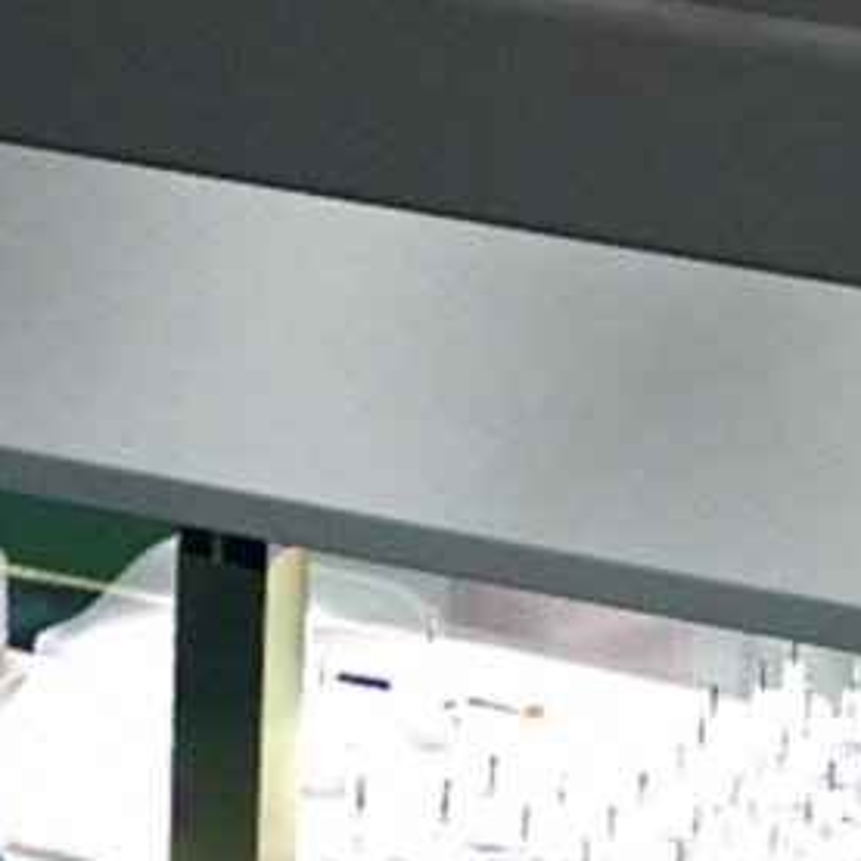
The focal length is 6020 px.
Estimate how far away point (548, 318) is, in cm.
206.6
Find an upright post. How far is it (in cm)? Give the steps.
Location: (256, 803)
Edges: (171, 747), (301, 751)
Size in the image = sqrt((301 - 171)^2 + (751 - 747)^2) = 130 px
Real size ≈ 5.6 cm
Distance from the camera = focal length * real size / size in the image = 6020 * 5.6 / 130 = 259.3 cm
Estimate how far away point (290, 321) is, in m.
2.051
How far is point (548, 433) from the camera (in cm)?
196.4
